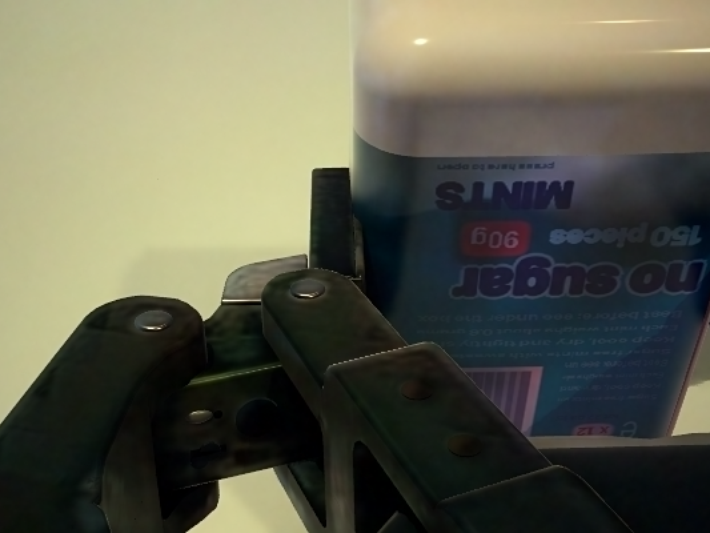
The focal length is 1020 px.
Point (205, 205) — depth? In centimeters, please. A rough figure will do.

29

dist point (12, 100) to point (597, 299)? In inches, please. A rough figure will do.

9

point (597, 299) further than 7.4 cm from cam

yes

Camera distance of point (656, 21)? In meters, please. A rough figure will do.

0.13

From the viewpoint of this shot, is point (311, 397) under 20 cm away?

yes

